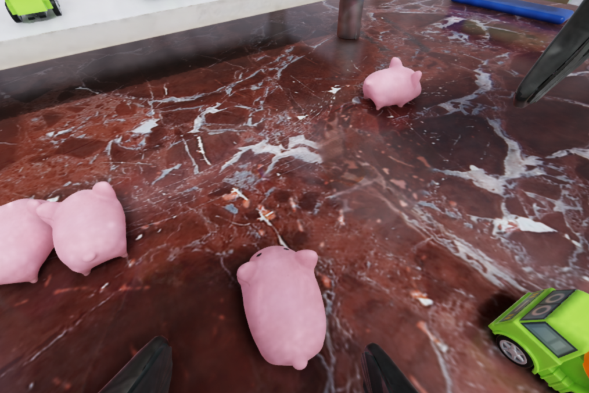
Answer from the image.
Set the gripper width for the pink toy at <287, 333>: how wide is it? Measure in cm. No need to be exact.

Roughly 3 cm.

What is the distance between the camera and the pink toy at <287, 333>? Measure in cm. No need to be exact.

About 10 cm.

